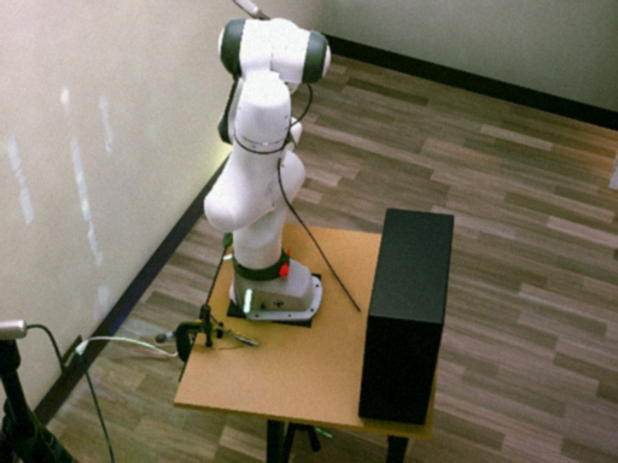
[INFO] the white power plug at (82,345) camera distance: 2.84 metres
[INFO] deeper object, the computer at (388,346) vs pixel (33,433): the computer at (388,346)
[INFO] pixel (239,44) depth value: 1.72 metres
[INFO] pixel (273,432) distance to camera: 2.19 metres
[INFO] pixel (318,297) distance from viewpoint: 2.17 metres
